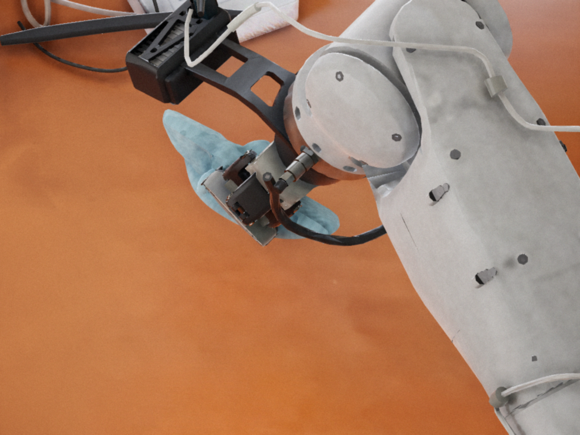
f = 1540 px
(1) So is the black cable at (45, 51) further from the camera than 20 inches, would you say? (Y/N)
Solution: Y
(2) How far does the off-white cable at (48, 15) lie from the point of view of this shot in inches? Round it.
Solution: 47 inches from the camera.
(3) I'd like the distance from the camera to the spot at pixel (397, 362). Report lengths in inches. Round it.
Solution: Looks like 42 inches.
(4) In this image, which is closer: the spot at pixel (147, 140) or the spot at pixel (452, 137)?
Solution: It looks like the spot at pixel (452, 137) is nearer.
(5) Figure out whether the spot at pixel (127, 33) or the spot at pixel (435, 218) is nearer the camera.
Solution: It looks like the spot at pixel (435, 218) is nearer.
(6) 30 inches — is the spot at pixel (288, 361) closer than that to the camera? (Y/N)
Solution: N
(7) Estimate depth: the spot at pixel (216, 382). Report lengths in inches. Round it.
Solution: Somewhere near 42 inches.
